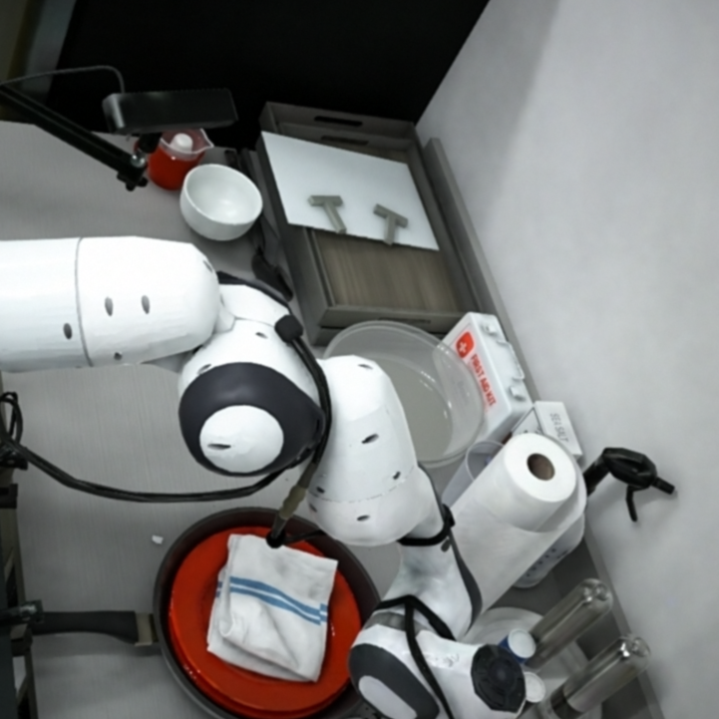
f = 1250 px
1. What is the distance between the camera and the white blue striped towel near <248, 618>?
Roughly 5.1 ft.
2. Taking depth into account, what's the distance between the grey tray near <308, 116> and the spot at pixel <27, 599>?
Roughly 3.4 ft.
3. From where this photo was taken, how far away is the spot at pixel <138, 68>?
Roughly 6.8 ft.
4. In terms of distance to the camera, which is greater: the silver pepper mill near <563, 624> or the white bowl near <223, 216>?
The white bowl.
